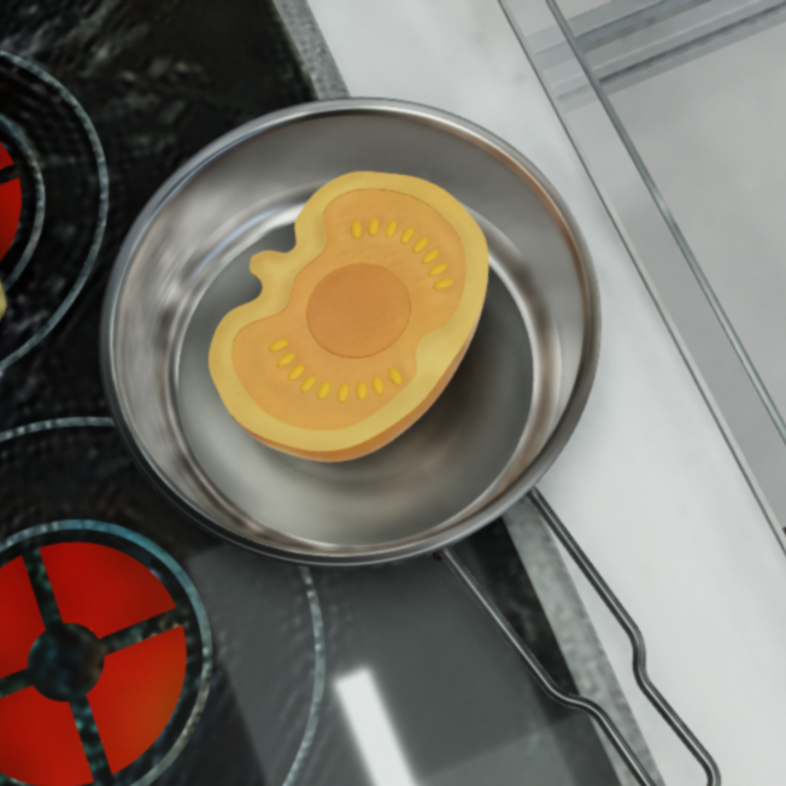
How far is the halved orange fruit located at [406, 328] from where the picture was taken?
27.2 cm

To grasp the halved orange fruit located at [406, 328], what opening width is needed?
4.7 cm

